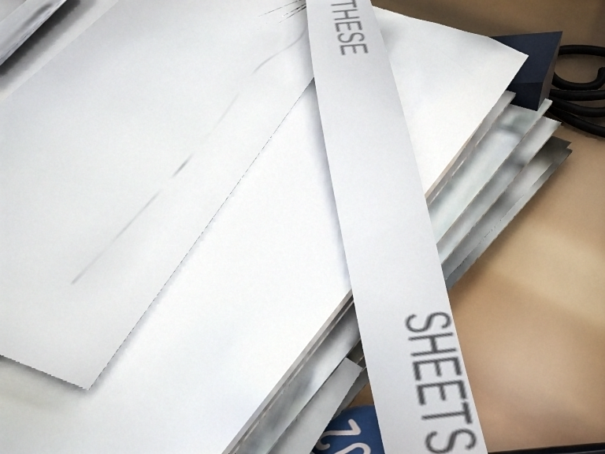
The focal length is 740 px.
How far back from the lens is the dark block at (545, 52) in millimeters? 241 millimetres.
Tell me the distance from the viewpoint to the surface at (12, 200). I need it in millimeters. 198 millimetres.
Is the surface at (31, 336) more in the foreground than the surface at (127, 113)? Yes.
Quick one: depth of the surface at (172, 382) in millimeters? 165 millimetres.
